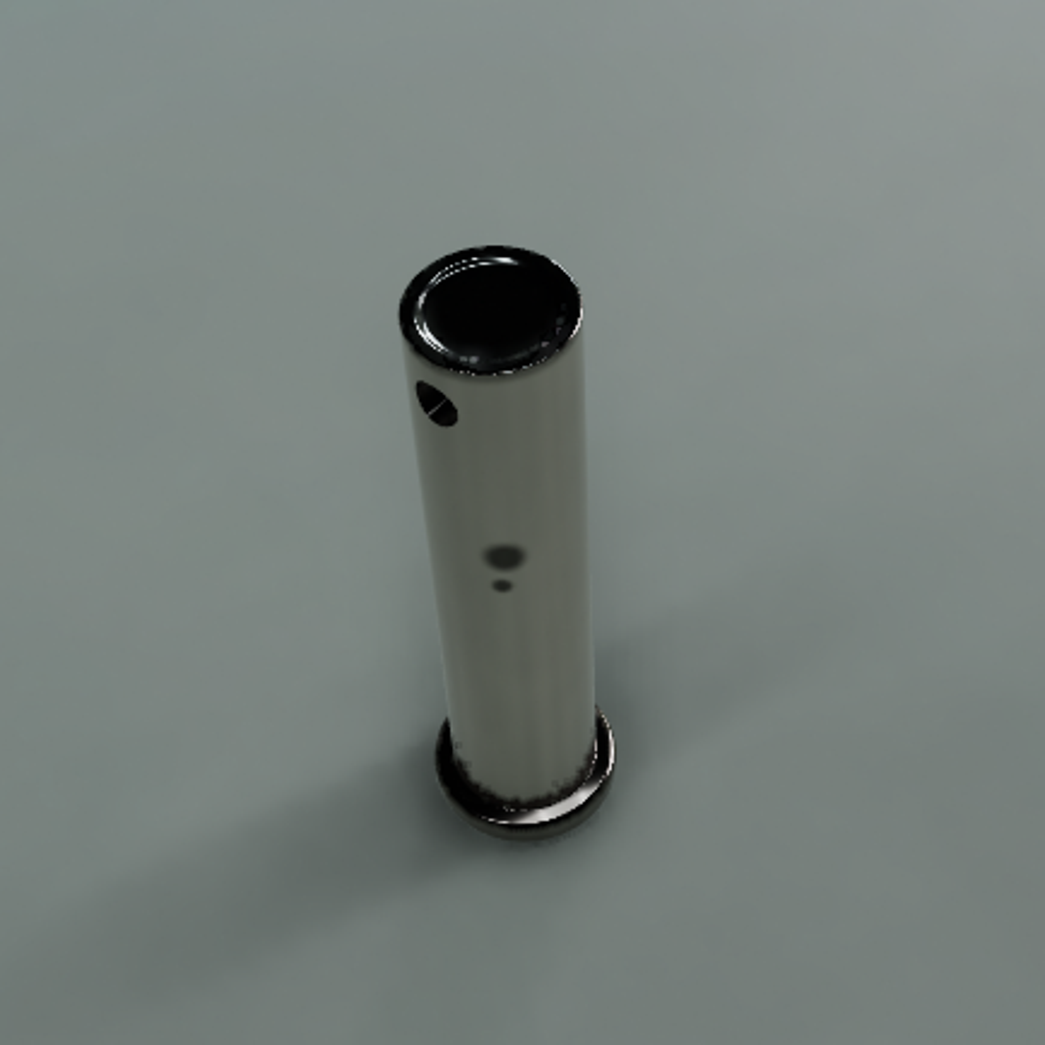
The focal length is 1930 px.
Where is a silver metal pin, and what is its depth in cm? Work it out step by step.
Pixel: (506, 636)
Opposite edges: (428, 550), (589, 537)
Apparent span = √((589 − 428)² + (550 − 537)²) = 162 px
Real span ≈ 1.3 cm
Depth = focal length × real span ÷ apparent span = 1930 × 1.3 ÷ 162 = 15.5 cm
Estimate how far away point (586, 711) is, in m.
0.179
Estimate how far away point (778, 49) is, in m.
0.269
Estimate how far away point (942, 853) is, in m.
0.182
